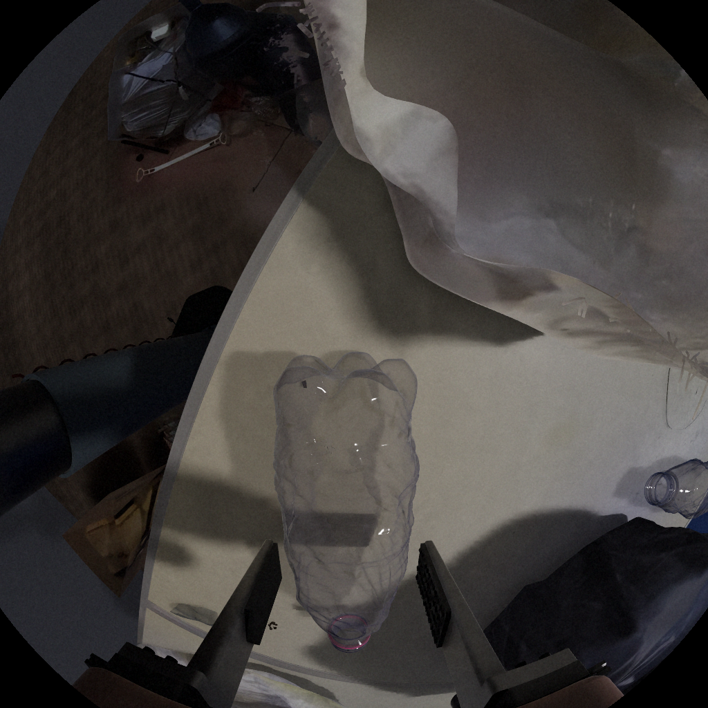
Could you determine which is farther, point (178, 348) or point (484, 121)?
point (178, 348)

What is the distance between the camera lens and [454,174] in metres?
0.080

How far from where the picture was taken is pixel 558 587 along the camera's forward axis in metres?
0.142

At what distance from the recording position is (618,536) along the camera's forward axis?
5.46 inches

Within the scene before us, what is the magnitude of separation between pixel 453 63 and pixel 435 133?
0.307 feet

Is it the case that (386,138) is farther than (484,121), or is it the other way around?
(484,121)

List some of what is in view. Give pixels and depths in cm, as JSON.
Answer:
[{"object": "plastic bag", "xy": [203, 119], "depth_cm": 83.5}, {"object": "translucent grey scrap", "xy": [204, 615], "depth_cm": 17.0}, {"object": "clear plastic bottle", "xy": [340, 538], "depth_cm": 9.5}, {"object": "white plastic strap", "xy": [200, 148], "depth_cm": 93.3}]

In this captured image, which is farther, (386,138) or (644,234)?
(644,234)

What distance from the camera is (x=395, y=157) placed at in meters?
0.085

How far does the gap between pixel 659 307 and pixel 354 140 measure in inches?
6.36

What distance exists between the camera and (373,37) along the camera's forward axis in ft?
0.334

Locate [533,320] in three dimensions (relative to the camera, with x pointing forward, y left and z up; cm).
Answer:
(10.2, -7.0, 1.3)

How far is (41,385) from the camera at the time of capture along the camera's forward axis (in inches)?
10.63

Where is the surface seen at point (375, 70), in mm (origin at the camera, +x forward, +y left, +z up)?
(109, -11, 151)

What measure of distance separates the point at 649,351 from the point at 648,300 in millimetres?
67

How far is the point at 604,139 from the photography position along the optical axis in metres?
0.108

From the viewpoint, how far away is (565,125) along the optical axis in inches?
4.25

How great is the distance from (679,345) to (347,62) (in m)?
0.160
